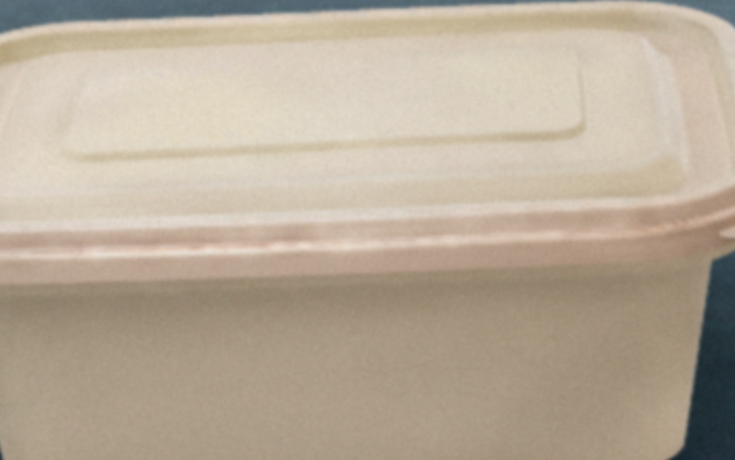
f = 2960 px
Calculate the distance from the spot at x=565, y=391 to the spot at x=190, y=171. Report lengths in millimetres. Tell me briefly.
The estimated distance from the spot at x=190, y=171 to the spot at x=565, y=391 is 88 millimetres.
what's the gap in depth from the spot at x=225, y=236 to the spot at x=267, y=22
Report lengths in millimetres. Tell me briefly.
Relative to the spot at x=225, y=236, the spot at x=267, y=22 is further back by 109 millimetres.
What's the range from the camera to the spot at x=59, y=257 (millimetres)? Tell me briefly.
The spot at x=59, y=257 sits 572 millimetres from the camera.
